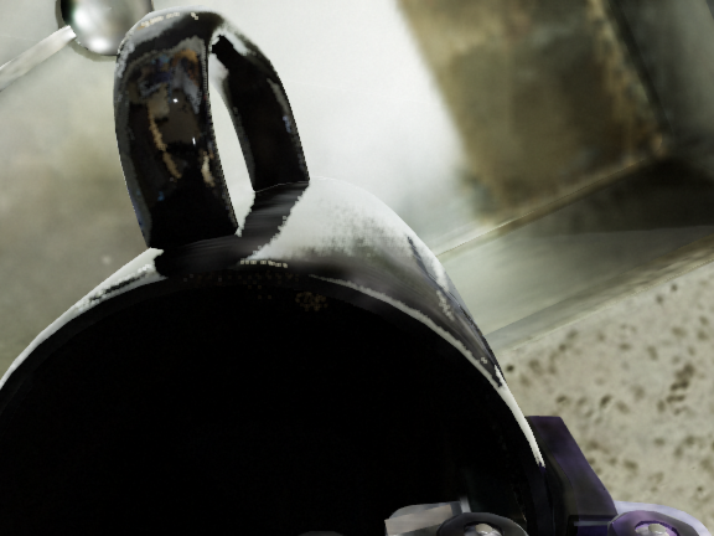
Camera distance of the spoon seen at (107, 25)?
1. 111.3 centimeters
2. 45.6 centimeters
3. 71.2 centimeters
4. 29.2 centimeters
2
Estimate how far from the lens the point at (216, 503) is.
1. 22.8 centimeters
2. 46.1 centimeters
1
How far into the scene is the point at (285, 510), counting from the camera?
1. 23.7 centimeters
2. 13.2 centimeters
1
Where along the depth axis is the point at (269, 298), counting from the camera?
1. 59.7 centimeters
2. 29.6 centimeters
2
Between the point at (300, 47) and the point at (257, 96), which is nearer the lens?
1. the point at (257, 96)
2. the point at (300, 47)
1
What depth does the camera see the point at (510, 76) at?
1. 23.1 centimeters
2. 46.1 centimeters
2
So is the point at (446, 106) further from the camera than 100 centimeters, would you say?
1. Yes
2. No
2
